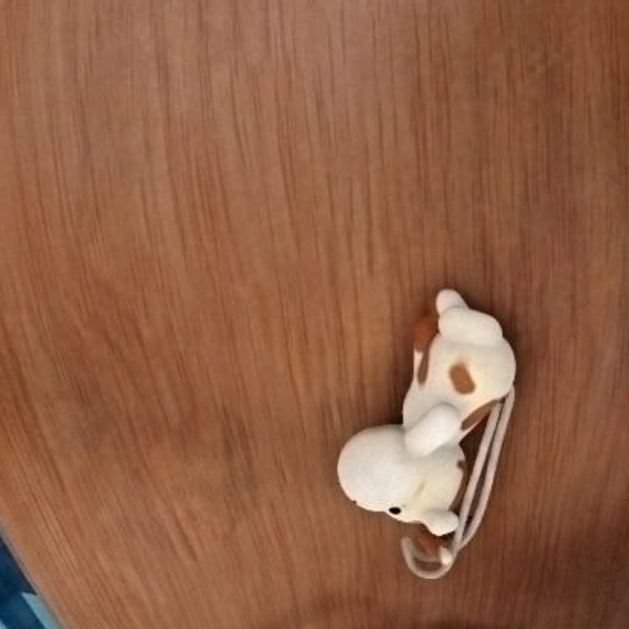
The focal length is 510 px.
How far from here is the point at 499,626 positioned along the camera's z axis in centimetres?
18.0

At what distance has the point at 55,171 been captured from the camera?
137 mm

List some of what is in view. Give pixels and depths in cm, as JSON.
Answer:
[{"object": "white brown toy", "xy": [385, 474], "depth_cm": 12.5}]

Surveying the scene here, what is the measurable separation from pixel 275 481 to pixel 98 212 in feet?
0.33

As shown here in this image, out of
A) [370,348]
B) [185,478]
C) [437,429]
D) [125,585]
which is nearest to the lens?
[437,429]

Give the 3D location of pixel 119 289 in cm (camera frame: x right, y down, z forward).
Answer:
(-5.9, -0.8, 14.7)

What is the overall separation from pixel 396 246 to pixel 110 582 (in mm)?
188

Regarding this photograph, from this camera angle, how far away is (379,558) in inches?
6.71

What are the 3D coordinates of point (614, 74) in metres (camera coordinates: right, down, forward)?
(0.080, -0.067, 0.111)

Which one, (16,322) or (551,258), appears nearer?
(551,258)

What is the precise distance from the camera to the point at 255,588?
0.18m

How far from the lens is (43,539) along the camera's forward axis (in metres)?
0.19

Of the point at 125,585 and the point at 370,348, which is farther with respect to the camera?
the point at 125,585

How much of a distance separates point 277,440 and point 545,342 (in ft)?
0.29

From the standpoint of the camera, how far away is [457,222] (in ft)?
0.43

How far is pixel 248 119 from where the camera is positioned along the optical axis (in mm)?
127

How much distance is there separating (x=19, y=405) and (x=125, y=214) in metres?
0.09

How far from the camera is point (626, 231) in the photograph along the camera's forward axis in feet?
0.41
